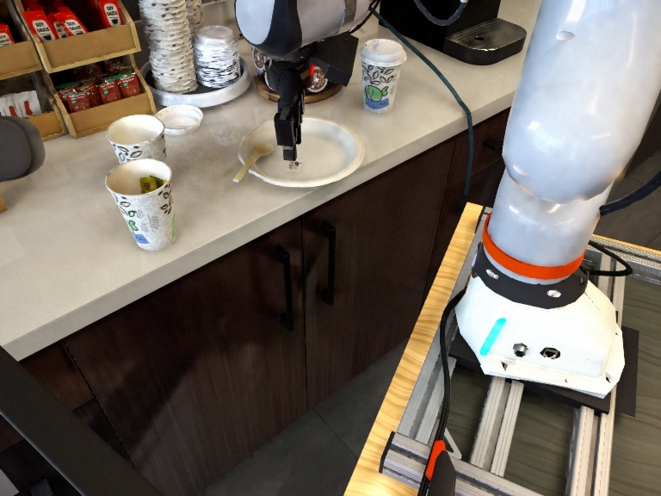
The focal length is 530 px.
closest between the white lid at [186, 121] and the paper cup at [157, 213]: the paper cup
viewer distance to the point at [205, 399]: 1.051 m
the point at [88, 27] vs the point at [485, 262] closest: the point at [485, 262]
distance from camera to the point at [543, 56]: 0.431 m
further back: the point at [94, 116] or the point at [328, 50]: the point at [94, 116]
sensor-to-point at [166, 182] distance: 0.715 m
